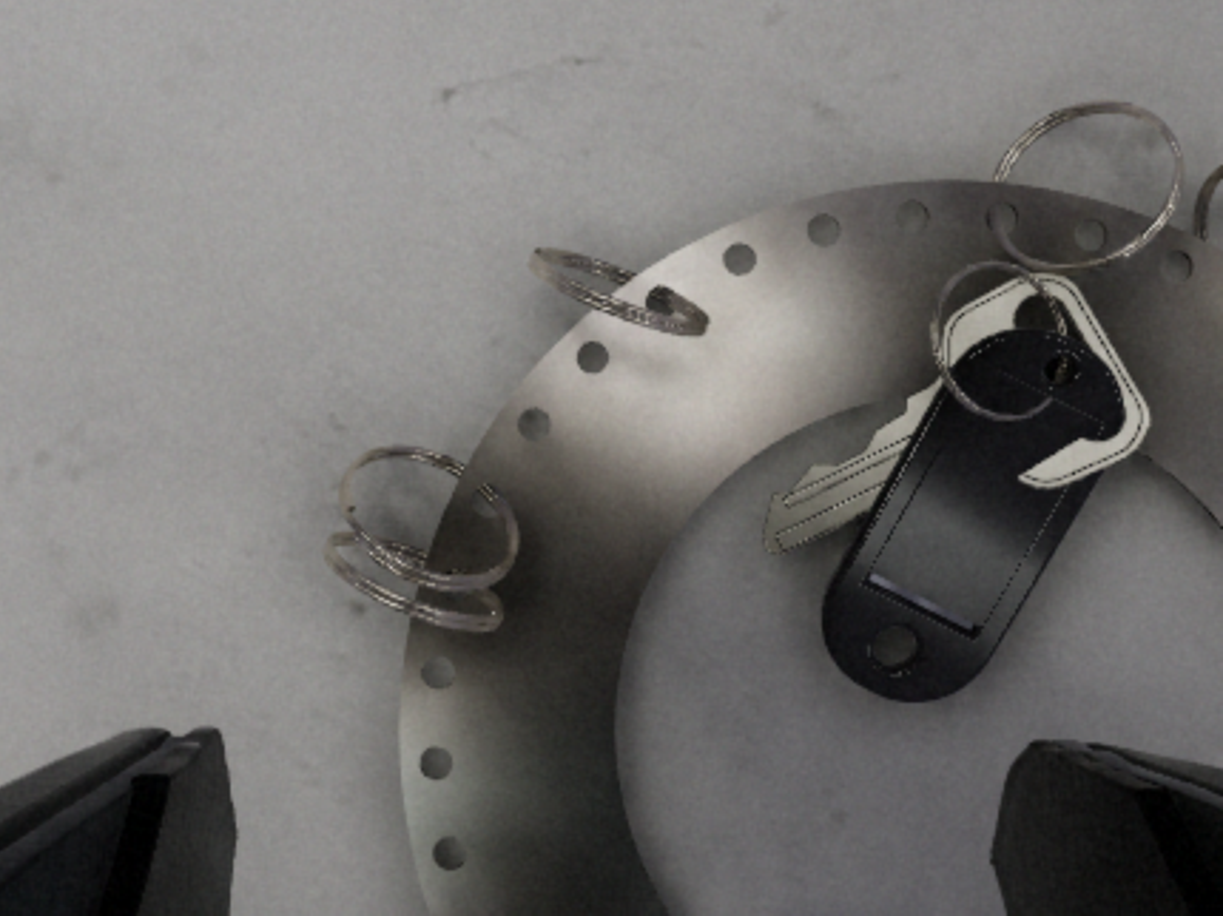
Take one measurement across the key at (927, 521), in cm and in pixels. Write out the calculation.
Physical size: about 5.3 cm
Endpoints: (825, 646), (1097, 315)
Size in the image = sqrt((1097 - 825)^2 + (646 - 315)^2) = 428 px
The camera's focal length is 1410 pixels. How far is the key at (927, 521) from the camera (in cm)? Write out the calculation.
Depth = focal length * physical size / size in the image = 1410 * 5.3 / 428 = 17.5 cm
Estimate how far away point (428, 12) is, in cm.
18.7
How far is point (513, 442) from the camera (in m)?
0.181
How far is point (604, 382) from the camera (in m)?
0.181
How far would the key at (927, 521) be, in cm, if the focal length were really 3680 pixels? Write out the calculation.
Depth = focal length * physical size / size in the image = 3680 * 5.3 / 428 = 45.6 cm
